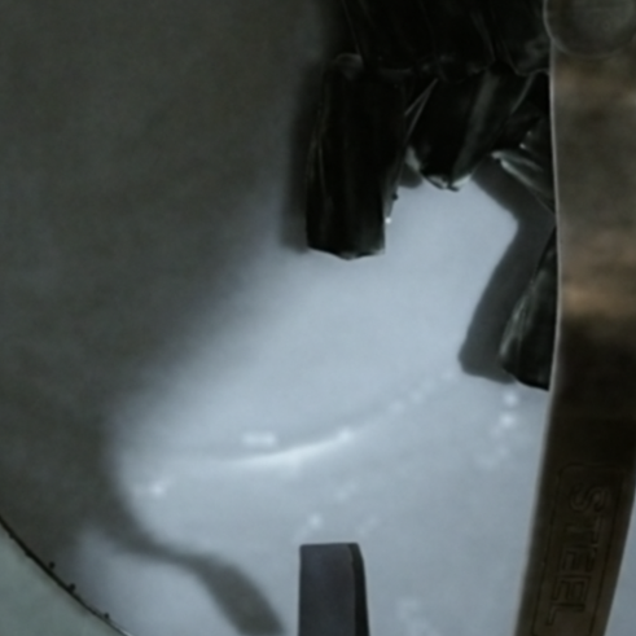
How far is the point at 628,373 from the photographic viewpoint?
0.552ft

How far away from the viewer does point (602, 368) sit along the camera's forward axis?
168 mm

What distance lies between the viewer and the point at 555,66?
0.593 feet

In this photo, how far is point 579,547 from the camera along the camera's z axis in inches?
7.00

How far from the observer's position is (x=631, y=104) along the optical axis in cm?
18.0

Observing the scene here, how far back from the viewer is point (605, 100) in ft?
0.590
